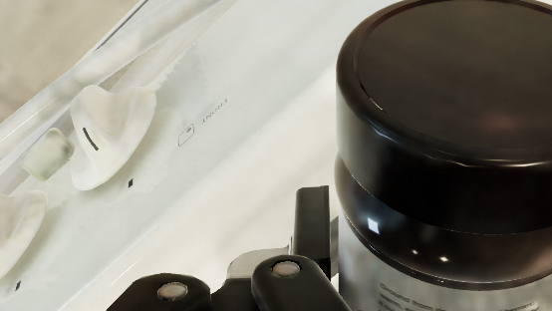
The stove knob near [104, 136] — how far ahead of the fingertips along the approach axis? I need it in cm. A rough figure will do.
14 centimetres
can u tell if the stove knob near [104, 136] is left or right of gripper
Left
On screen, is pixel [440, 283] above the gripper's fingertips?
No
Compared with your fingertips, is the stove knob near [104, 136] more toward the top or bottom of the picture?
Top
